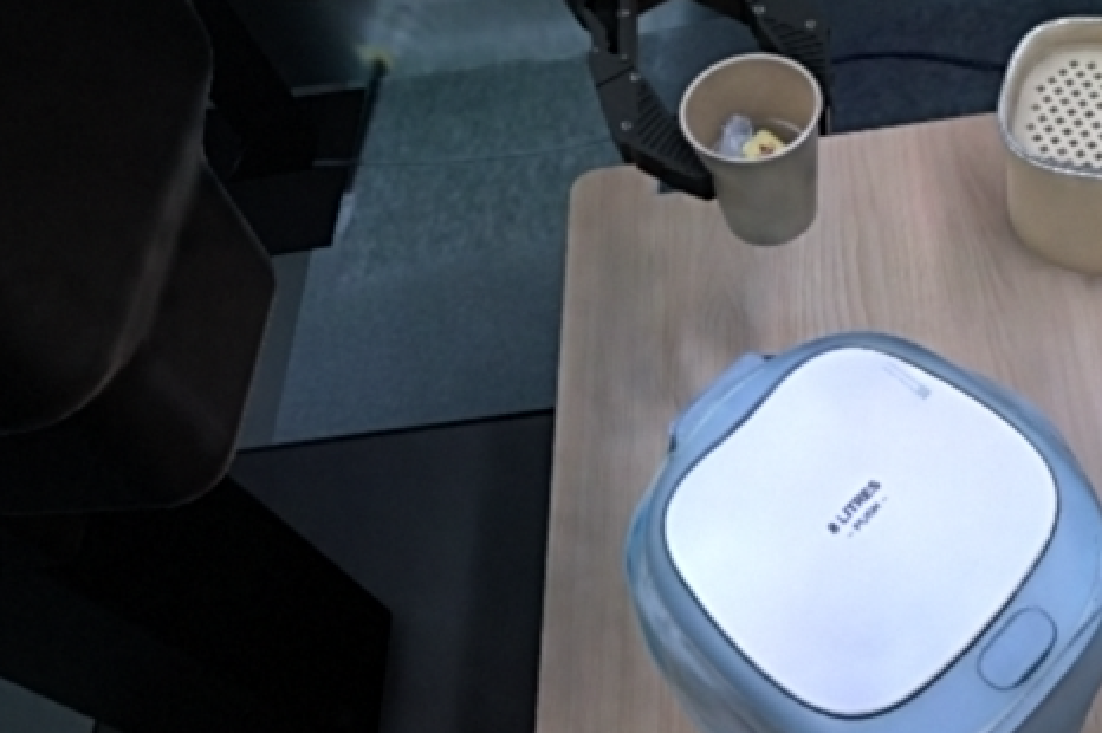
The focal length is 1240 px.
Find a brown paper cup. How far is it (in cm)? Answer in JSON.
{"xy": [769, 213], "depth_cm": 62.5}
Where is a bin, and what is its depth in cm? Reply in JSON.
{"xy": [940, 606], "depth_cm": 55.1}
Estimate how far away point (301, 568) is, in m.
1.094
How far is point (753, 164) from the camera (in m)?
0.586
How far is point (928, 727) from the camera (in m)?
0.529
